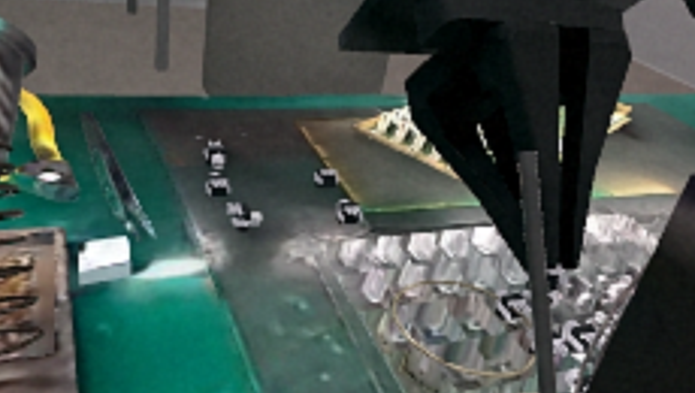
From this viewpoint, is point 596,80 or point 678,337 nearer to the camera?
point 678,337

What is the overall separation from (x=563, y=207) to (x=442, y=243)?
108 millimetres

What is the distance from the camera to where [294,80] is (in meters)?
0.68

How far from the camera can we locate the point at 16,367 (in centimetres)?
20.4

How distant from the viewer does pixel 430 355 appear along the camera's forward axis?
9.75 inches

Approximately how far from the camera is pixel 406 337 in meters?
0.26

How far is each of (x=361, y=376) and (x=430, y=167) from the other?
191mm

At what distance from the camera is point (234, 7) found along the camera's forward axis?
63.7 centimetres

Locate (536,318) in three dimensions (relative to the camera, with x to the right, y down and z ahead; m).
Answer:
(0.044, 0.028, 0.155)

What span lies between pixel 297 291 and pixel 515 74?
130 mm

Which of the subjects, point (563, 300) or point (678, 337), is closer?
point (678, 337)

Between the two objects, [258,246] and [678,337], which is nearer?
[678,337]

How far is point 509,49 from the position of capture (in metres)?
0.20

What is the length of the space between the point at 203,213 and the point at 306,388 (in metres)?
0.12

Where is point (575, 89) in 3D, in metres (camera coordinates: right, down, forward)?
(0.076, -0.035, 0.223)

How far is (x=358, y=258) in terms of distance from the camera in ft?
1.00

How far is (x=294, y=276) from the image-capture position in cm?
29.0
